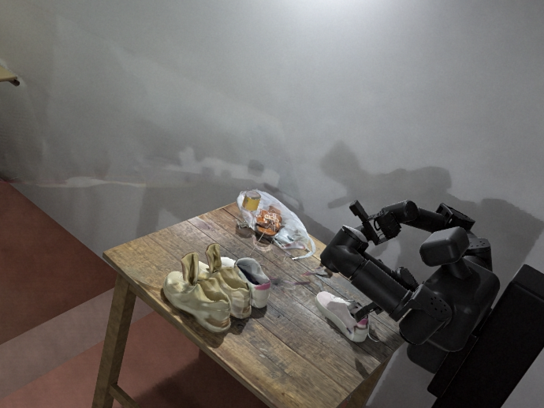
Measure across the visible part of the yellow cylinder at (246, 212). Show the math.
Real size ≈ 16.8 cm
Edges: (242, 227), (255, 188)
Size in the image = sqrt((255 - 242)^2 + (227 - 188)^2) = 41 px
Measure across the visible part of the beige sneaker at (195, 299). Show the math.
Real size ≈ 15.6 cm
Edges: (181, 310), (219, 282)
Size in the image = sqrt((219 - 181)^2 + (310 - 282)^2) = 47 px
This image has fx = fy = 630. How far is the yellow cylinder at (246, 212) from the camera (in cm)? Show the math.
Distance = focal length * real size / size in the image = 630 * 16.8 / 41 = 258.1 cm
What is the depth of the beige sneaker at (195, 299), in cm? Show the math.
Distance = focal length * real size / size in the image = 630 * 15.6 / 47 = 209.1 cm
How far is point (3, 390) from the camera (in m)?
2.884
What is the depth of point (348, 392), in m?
2.010
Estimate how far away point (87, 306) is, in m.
3.465
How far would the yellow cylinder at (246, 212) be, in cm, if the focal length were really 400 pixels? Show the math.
Distance = focal length * real size / size in the image = 400 * 16.8 / 41 = 163.9 cm
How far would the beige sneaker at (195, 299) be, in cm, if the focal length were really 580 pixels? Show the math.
Distance = focal length * real size / size in the image = 580 * 15.6 / 47 = 192.5 cm
